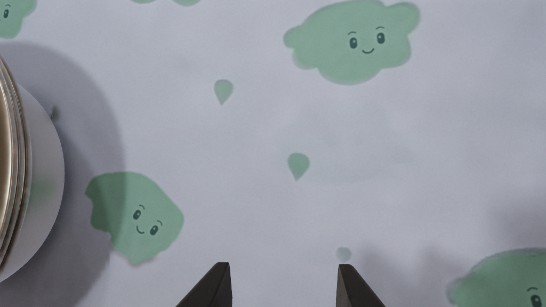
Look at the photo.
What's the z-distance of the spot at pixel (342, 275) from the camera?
9.4 centimetres
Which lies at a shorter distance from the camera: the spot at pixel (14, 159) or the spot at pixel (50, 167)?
the spot at pixel (14, 159)
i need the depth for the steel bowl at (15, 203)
19.2 centimetres
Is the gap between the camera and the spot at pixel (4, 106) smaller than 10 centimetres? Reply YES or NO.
NO
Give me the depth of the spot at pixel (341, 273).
9.6 centimetres
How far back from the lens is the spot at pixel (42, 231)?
24.4 centimetres
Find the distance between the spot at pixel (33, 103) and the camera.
24.8 centimetres
